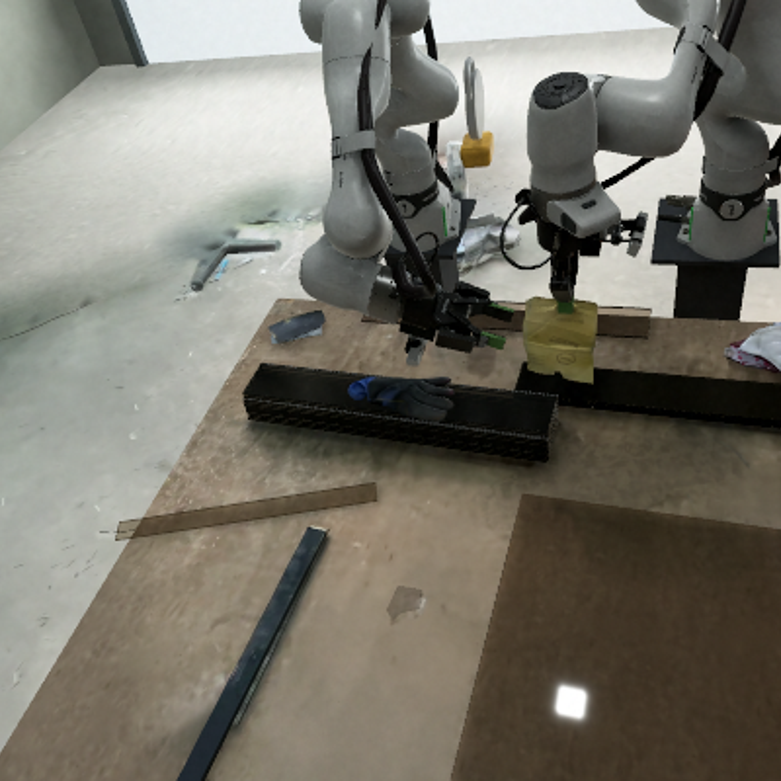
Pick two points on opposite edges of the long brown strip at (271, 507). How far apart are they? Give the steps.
Actual size: about 46.8 cm
Edge pixels: (117, 531), (376, 491)
Size in the image = sqrt((376 - 117)^2 + (531 - 491)^2) = 262 px
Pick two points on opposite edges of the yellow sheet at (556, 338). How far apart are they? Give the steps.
Actual size: about 11.3 cm
Edge pixels: (523, 336), (595, 342)
Size in the image = sqrt((595 - 523)^2 + (342 - 336)^2) = 72 px
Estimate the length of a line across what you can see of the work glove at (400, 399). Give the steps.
Actual size: about 17.7 cm
Edge pixels: (353, 399), (449, 399)
Size in the image = 449 - 353 = 96 px
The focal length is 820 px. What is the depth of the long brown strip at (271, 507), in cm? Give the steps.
Depth = focal length * actual size / size in the image = 820 * 46.8 / 262 = 146.5 cm
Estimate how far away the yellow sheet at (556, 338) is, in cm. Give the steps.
Depth = focal length * actual size / size in the image = 820 * 11.3 / 72 = 128.7 cm
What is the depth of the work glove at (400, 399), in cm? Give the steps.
Depth = focal length * actual size / size in the image = 820 * 17.7 / 96 = 151.2 cm
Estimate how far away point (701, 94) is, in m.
1.08
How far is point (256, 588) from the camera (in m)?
1.32
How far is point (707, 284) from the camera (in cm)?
175.3
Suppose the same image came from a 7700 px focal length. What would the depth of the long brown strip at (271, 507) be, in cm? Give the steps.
Depth = focal length * actual size / size in the image = 7700 * 46.8 / 262 = 1375.4 cm
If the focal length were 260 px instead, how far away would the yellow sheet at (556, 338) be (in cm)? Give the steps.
Depth = focal length * actual size / size in the image = 260 * 11.3 / 72 = 40.8 cm
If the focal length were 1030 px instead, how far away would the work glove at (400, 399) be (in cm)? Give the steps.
Depth = focal length * actual size / size in the image = 1030 * 17.7 / 96 = 189.9 cm
